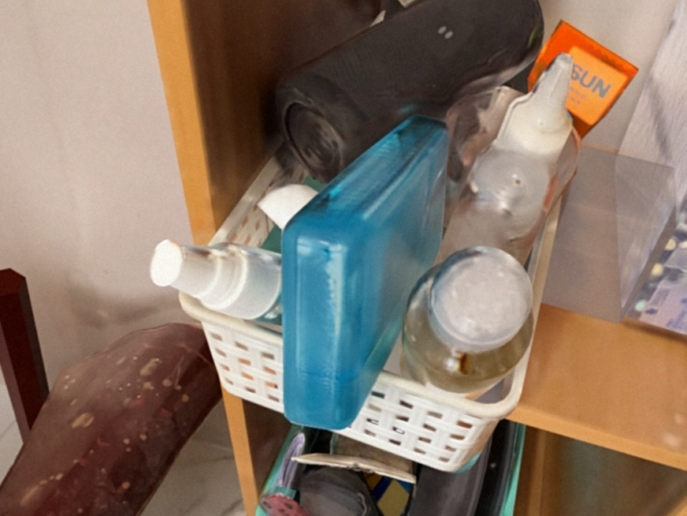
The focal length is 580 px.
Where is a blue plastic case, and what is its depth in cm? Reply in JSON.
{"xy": [353, 241], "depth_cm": 14.8}
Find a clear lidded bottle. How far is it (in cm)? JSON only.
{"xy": [478, 294], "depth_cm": 15.2}
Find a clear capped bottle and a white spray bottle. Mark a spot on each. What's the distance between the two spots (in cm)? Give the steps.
Clear capped bottle: at (520, 169), depth ≈ 20.5 cm
White spray bottle: at (229, 272), depth ≈ 19.1 cm
Gap in the image plane ≈ 10.6 cm
Depth gap = 20.5 − 19.1 = 1.4 cm
Total distance = √(gap in the image plane² + depth gap²) = √(10.6² + 1.4²) = 10.7 cm
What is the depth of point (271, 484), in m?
0.454
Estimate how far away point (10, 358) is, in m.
0.668
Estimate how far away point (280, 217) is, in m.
0.252
